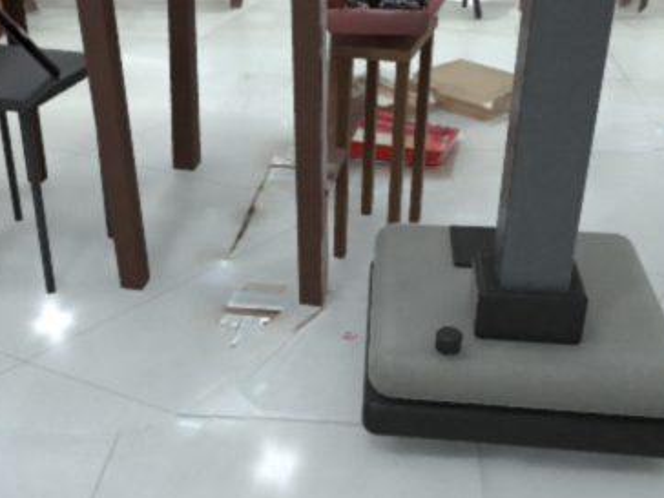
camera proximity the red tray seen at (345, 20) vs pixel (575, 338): Pixel (575, 338).
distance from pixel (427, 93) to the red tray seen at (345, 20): 0.37 meters.
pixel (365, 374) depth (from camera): 1.53 meters.
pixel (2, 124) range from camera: 2.05 meters.
